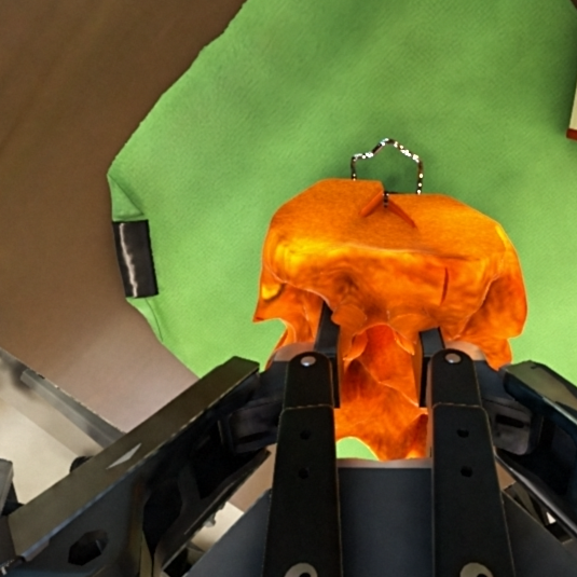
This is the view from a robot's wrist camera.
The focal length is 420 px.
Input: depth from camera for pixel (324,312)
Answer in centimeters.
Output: Around 14.5 centimeters.
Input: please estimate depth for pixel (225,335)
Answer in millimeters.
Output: Around 280 millimeters.
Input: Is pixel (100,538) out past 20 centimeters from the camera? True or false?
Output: False.
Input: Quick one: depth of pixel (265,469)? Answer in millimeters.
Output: Around 328 millimeters.
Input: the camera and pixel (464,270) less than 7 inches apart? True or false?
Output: True.
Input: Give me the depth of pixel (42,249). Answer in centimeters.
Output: Around 27.9 centimeters.
